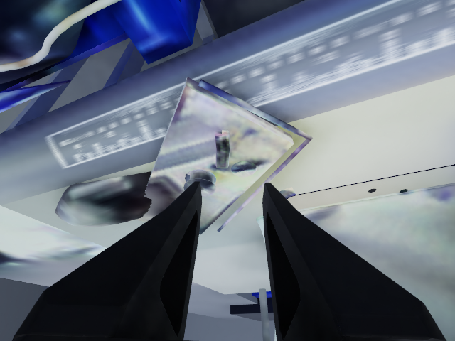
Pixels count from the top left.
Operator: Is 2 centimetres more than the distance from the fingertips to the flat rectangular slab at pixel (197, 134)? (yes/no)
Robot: no
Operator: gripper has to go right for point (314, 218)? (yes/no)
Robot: yes
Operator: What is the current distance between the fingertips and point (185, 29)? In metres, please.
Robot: 0.087 metres
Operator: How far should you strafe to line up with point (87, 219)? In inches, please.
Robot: left: 4.3 inches
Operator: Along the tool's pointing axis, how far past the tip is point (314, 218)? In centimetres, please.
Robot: 4.6 centimetres
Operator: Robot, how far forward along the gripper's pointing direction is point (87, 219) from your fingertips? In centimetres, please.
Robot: 2.2 centimetres
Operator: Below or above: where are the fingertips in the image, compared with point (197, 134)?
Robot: below
